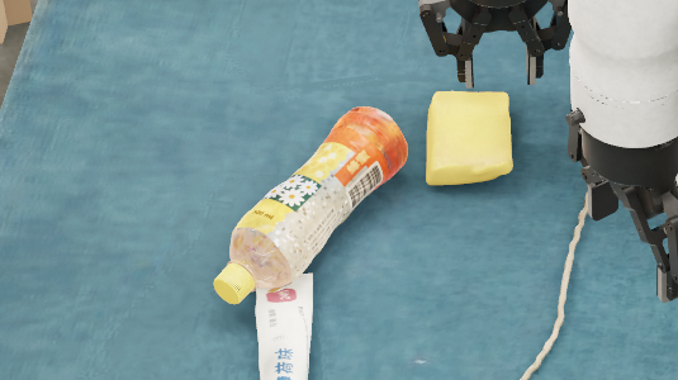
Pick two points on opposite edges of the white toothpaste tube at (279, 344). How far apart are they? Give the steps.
Actual span ~ 4.3 cm
Opposite edges: (258, 344), (310, 344)
Apparent span = 310 - 258 = 52 px
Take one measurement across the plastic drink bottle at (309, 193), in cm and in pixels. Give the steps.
Actual span ~ 5.9 cm
Opposite edges: (291, 175), (340, 223)
Apparent span = sqrt((340 - 291)**2 + (223 - 175)**2) = 69 px
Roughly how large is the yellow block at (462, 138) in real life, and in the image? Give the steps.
Actual span ~ 7.5 cm
Opposite edges: (427, 138), (510, 138)
Apparent span = 510 - 427 = 83 px
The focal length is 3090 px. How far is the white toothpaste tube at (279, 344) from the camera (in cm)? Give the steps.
Distance from the camera = focal length * actual span / apparent span = 3090 * 4.3 / 52 = 255.5 cm
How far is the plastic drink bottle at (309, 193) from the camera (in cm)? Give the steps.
Distance from the camera = focal length * actual span / apparent span = 3090 * 5.9 / 69 = 264.2 cm
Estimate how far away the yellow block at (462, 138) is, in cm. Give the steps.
Distance from the camera = focal length * actual span / apparent span = 3090 * 7.5 / 83 = 279.2 cm
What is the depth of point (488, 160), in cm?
267.2
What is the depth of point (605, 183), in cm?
223.7
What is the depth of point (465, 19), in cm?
261.4
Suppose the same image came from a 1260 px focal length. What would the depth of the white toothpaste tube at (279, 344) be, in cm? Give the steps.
Distance from the camera = focal length * actual span / apparent span = 1260 * 4.3 / 52 = 104.2 cm
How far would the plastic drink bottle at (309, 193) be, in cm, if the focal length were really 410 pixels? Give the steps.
Distance from the camera = focal length * actual span / apparent span = 410 * 5.9 / 69 = 35.1 cm
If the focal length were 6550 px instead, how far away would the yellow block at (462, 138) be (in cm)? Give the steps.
Distance from the camera = focal length * actual span / apparent span = 6550 * 7.5 / 83 = 591.9 cm
